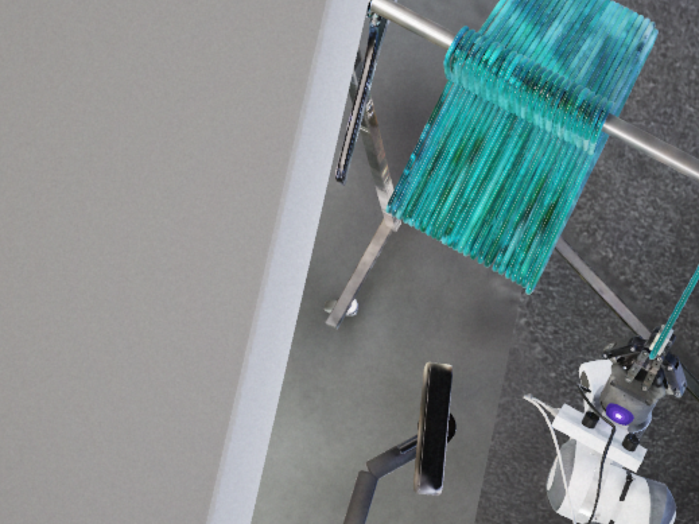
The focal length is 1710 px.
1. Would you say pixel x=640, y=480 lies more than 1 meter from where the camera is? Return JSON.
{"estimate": true}
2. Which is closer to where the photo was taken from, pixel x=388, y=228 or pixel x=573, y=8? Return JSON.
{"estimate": "pixel x=573, y=8"}
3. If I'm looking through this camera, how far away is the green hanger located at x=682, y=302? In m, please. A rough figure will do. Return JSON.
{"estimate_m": 2.3}
